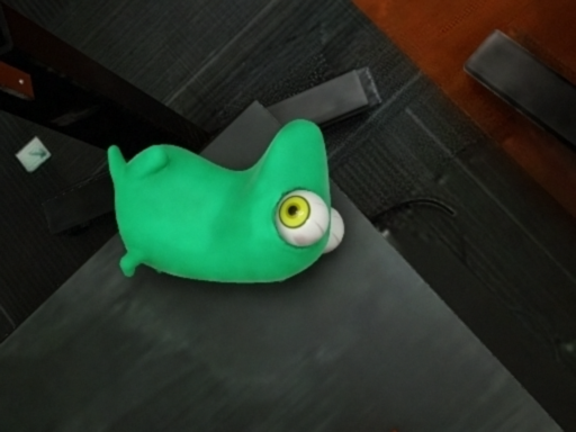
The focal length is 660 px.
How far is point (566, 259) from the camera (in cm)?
103.6
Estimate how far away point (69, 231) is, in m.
1.179
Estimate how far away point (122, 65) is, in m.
1.241
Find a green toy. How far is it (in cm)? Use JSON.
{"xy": [209, 213], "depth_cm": 33.9}
